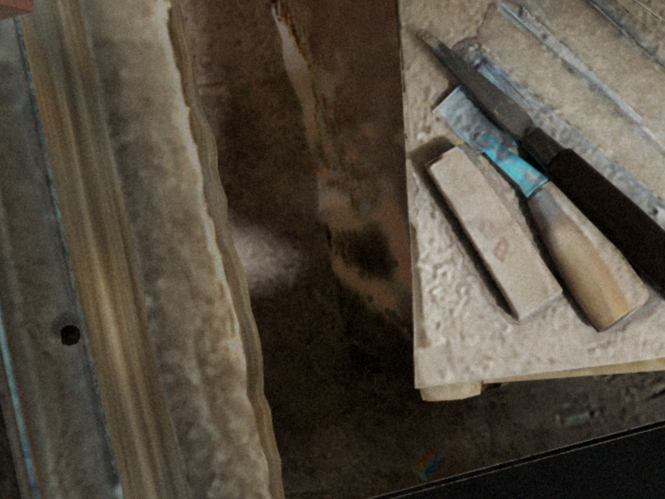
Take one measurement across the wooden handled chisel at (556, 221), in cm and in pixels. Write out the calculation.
True size ~ 21.3 cm
Edges: (456, 87), (627, 317)
Size in pixels = sqrt((627 - 456)**2 + (317 - 87)**2) = 287 px
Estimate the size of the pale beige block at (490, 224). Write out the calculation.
True size ~ 13.3 cm
Edges: (446, 151), (541, 307)
Size in pixels = sqrt((541 - 446)**2 + (307 - 151)**2) = 183 px
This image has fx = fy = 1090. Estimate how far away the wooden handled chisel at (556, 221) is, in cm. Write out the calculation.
Distance = focal length * true size / size in pixels = 1090 * 21.3 / 287 = 80.9 cm
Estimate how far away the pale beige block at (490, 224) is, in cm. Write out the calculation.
Distance = focal length * true size / size in pixels = 1090 * 13.3 / 183 = 79.2 cm
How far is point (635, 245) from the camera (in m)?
0.752
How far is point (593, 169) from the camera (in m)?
0.773
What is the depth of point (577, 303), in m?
0.773
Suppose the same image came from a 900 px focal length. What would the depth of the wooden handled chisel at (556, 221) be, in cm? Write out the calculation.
Distance = focal length * true size / size in pixels = 900 * 21.3 / 287 = 66.8 cm
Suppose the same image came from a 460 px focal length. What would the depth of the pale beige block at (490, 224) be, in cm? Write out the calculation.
Distance = focal length * true size / size in pixels = 460 * 13.3 / 183 = 33.4 cm
